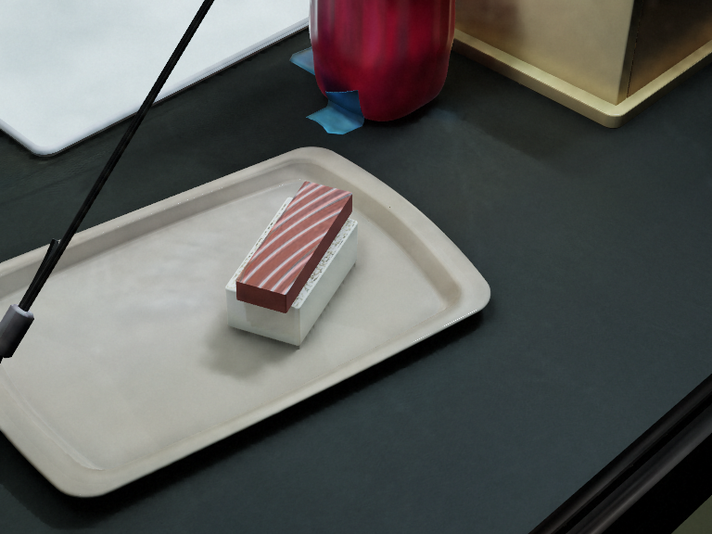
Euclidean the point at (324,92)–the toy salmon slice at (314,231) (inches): 6.2
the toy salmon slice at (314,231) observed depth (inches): 25.0
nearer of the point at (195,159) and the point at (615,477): point at (615,477)
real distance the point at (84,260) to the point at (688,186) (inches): 11.9
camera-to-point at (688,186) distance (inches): 28.6
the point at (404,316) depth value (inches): 25.4
